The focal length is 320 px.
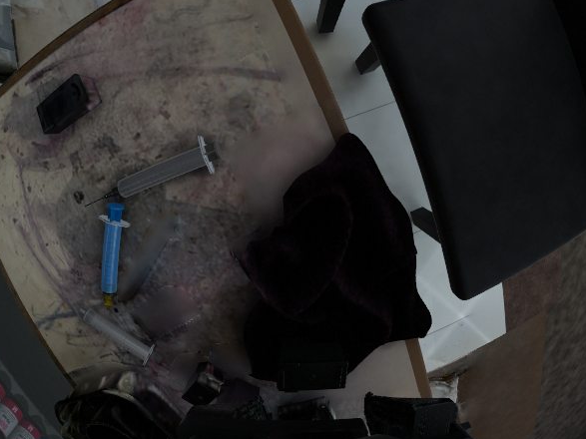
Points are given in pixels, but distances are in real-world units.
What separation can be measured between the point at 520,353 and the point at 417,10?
1421mm

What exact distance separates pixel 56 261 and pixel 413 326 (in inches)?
13.82

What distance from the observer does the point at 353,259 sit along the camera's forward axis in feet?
0.831

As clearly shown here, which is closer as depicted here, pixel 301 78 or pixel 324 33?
pixel 301 78

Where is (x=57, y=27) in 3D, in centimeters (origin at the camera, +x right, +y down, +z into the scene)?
(-54.1, -44.1, 50.4)

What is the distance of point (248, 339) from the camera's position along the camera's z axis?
260mm

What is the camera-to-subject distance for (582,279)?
1020 mm

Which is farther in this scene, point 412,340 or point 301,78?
point 412,340

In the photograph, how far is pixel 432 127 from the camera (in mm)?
442

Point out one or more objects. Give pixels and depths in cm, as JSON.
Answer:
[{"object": "clear syringe", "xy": [137, 182], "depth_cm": 22.6}, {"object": "blue syringe", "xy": [107, 265], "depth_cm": 24.3}, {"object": "black ink cartridge", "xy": [302, 374], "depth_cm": 23.5}, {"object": "dark purple cloth", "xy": [340, 279], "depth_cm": 23.5}]

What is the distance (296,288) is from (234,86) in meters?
0.161

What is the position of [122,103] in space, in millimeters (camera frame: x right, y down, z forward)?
(-139, -95, 225)

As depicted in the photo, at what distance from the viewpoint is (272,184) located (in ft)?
0.795

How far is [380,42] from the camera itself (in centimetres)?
42.2

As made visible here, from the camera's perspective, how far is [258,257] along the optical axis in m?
0.241

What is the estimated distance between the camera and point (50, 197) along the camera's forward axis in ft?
0.797

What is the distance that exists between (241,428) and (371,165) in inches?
7.48

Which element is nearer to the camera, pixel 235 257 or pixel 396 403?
pixel 396 403
